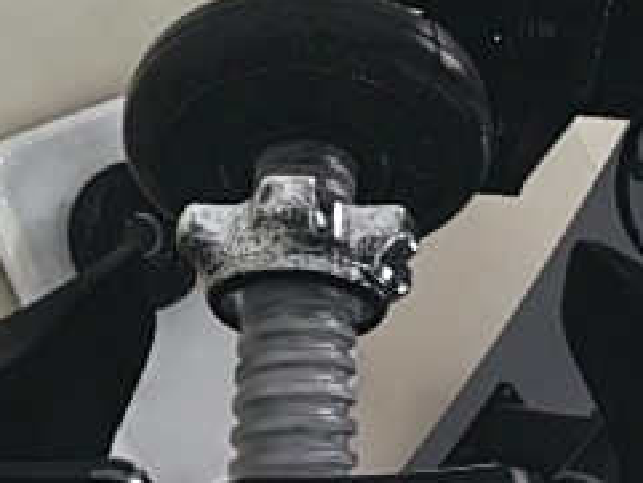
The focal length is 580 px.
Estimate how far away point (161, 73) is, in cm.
11.3
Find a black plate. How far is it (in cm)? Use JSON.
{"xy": [414, 73], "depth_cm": 11.4}
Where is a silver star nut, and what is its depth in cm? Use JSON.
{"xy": [270, 225], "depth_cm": 10.5}
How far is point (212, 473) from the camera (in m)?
0.345
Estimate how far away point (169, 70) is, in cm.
11.2
